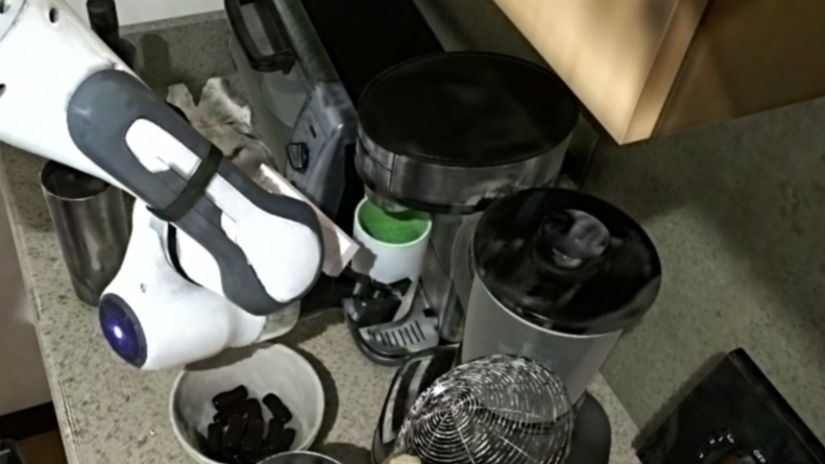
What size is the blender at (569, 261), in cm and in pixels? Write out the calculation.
Physical span: about 15.2 cm
Edges: (474, 230), (659, 291)
Span in the image = sqrt((659 - 474)^2 + (291 - 230)^2) = 195 px
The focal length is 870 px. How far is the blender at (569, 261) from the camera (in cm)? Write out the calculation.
Depth = focal length * physical span / span in the image = 870 * 15.2 / 195 = 67.8 cm
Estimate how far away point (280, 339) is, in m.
1.035
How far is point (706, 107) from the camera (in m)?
0.417
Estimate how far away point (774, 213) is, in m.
0.728
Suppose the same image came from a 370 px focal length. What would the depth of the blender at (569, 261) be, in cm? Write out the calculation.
Depth = focal length * physical span / span in the image = 370 * 15.2 / 195 = 28.8 cm
